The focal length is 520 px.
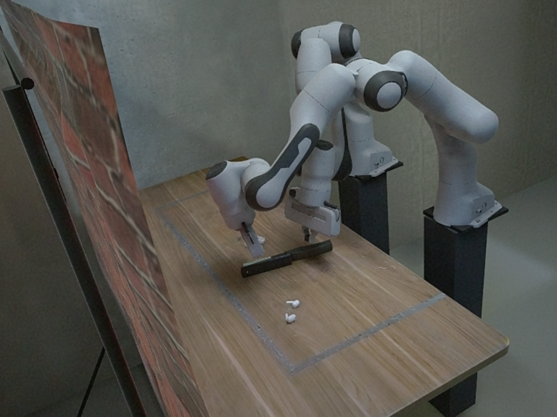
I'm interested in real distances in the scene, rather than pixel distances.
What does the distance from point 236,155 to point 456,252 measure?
1.108 meters

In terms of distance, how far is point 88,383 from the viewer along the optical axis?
95.16 inches

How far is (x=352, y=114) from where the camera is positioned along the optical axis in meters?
1.923

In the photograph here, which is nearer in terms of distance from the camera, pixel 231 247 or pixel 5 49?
pixel 5 49

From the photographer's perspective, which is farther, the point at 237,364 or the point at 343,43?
the point at 343,43

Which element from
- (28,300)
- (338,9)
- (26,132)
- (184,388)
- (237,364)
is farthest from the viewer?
(338,9)

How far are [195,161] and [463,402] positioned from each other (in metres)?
1.468

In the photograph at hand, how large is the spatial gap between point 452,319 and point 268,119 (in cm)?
136.9

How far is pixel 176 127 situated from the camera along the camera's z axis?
2169 millimetres

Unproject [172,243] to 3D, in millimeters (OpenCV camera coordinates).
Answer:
(-361, 120, 1769)

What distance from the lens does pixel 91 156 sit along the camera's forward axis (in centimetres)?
57.3

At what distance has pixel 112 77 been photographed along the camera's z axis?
6.483 feet

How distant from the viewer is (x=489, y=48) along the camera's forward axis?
284.5 cm

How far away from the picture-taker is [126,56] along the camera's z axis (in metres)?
1.974

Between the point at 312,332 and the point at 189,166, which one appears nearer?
the point at 312,332

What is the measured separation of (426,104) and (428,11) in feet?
4.565

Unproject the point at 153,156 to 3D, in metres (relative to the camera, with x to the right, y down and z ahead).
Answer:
(-0.524, -0.220, 2.166)

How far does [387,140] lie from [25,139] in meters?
2.277

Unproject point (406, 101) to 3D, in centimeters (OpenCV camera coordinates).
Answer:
(67.0, -56.0, 270.6)

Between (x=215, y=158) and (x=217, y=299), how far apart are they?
0.972 meters

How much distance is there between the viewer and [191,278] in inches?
61.98

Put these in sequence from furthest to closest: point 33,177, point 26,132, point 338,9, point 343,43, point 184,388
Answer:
point 338,9, point 33,177, point 343,43, point 184,388, point 26,132

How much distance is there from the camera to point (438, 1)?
8.430 feet
